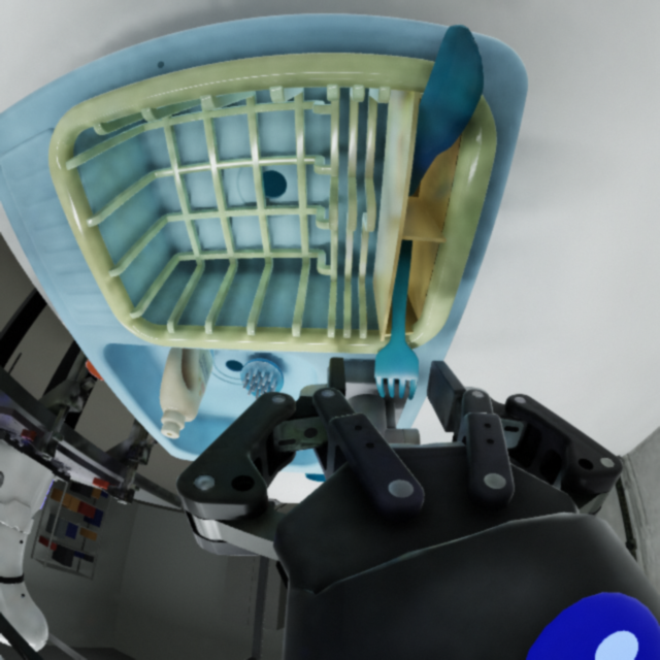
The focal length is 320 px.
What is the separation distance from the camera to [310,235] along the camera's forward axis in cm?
19.6

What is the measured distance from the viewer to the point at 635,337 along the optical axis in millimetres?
303

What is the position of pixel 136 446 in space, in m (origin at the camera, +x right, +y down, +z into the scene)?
(-0.356, 0.214, 0.497)

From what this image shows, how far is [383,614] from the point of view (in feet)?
0.098

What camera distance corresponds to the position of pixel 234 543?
0.071 meters

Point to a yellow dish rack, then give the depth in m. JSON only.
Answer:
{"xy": [434, 265], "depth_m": 0.139}

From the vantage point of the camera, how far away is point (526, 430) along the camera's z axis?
0.118 m

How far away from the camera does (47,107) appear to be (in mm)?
78

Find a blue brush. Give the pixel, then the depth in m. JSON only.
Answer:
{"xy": [259, 374], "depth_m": 0.279}

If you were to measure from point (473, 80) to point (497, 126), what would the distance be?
0.118ft

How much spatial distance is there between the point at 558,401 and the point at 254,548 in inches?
20.27

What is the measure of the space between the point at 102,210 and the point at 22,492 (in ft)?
1.911

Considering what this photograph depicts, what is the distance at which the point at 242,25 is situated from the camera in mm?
71

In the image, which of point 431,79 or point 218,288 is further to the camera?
point 218,288

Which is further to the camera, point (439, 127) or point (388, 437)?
point (388, 437)

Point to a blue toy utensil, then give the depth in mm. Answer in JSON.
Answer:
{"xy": [444, 124], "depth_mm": 88}

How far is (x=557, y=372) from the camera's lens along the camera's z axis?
1.176ft

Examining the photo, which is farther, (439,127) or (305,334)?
(305,334)

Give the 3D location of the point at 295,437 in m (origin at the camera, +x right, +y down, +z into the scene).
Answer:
(-0.013, 0.040, 0.116)

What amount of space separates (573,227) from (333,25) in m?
0.251

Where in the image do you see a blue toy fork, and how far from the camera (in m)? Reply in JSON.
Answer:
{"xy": [399, 364], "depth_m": 0.168}
